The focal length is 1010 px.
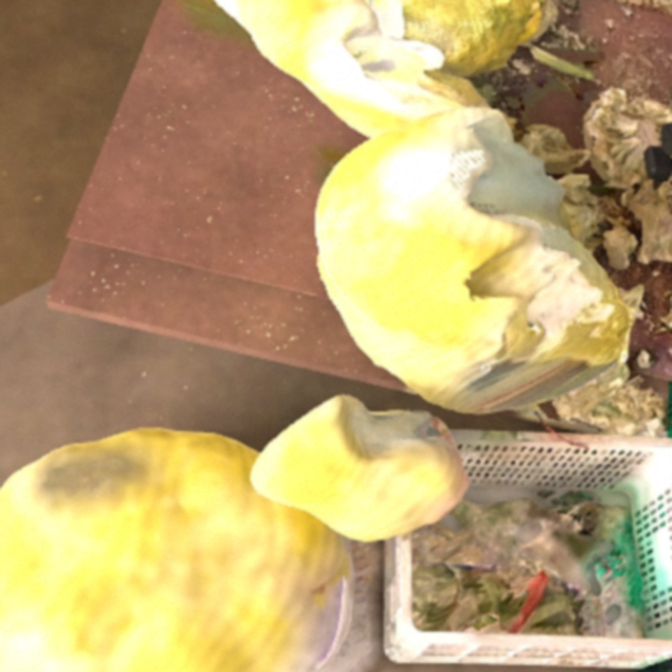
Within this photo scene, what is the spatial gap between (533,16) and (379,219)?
27.78 inches

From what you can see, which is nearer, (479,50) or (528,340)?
(528,340)

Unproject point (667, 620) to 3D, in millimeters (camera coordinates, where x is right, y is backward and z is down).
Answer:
(605, -1856, 515)

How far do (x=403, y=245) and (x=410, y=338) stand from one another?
176 millimetres

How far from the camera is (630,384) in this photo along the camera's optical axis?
184.6 centimetres

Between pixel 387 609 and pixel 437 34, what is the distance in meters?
1.090

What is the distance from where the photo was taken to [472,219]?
4.975ft

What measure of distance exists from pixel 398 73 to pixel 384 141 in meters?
0.136

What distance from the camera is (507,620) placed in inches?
72.81

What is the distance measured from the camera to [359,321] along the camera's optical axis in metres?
1.699

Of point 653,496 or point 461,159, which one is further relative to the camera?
point 653,496

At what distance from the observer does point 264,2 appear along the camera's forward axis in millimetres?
1701

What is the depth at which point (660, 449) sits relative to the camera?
180.0 cm

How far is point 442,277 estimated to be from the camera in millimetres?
1524

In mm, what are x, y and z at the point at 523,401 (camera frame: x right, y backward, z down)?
(326, -1748, 113)

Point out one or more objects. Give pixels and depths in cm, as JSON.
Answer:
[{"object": "large cauliflower chunk", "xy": [655, 208], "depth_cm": 189.6}, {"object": "yellow mesh sack", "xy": [460, 289], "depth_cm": 151.9}]

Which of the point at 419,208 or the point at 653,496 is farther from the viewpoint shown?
the point at 653,496

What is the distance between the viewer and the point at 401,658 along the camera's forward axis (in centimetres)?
187.7
